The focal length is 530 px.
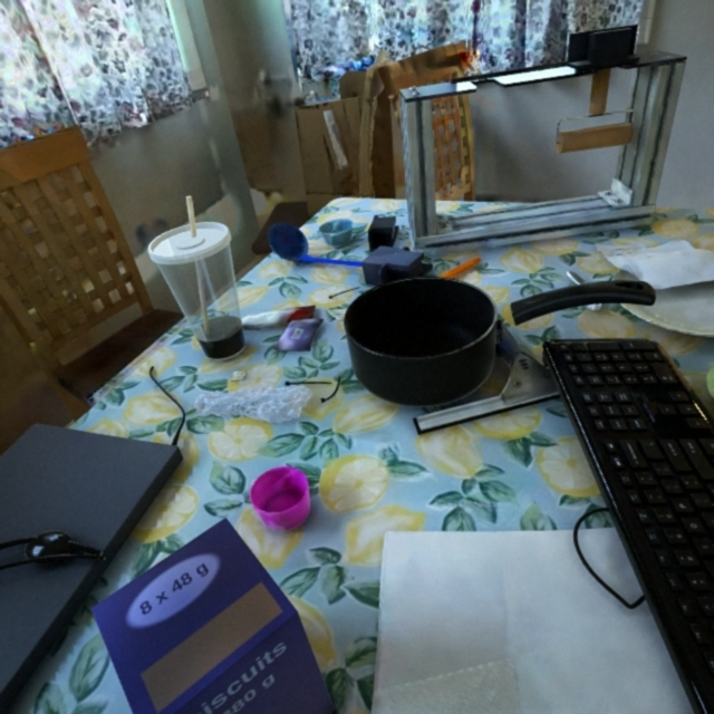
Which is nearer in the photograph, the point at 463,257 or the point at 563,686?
the point at 563,686

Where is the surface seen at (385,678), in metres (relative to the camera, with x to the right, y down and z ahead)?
(0.022, 0.244, 0.402)

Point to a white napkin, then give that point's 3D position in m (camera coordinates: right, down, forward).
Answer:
(694, 268), at (0.476, -0.125, 0.749)

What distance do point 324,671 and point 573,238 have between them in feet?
2.671

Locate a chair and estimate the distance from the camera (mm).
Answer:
(57, 156), 1341 mm

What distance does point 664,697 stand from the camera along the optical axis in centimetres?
36.9

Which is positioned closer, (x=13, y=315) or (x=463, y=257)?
(x=463, y=257)

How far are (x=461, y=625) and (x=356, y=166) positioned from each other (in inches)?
65.10

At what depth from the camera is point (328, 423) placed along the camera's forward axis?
640 millimetres

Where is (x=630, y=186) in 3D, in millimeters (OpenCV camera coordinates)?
(478, -297, 925)

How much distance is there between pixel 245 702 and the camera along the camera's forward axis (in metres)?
0.312

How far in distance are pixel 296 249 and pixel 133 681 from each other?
32.41 inches

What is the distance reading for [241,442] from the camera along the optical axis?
633 mm

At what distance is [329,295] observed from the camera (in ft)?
2.932

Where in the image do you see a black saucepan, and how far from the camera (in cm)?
(396, 358), 58.5 cm

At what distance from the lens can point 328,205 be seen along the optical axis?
1234mm

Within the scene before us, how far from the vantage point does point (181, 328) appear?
1.443 metres

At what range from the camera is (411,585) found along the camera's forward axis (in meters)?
0.459

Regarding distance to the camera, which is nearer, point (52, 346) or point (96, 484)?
point (96, 484)

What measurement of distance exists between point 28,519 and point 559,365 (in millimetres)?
592
